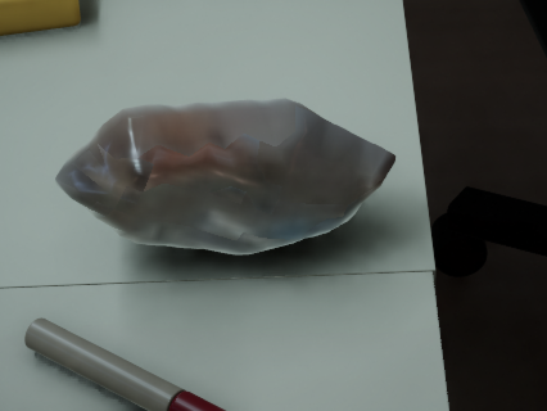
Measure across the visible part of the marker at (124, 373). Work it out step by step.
True size ≈ 1.5 cm
Endpoints: (114, 392), (130, 362)
Size in the image = √((130 - 114)² + (392 - 362)²) = 34 px
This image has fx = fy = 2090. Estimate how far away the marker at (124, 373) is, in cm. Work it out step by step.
Depth = focal length · true size / size in the image = 2090 · 1.5 / 34 = 92.2 cm
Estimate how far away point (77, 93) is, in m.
1.113
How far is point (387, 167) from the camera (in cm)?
98.4
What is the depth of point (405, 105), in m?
1.093
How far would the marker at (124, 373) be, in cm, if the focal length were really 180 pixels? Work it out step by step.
Depth = focal length · true size / size in the image = 180 · 1.5 / 34 = 7.9 cm
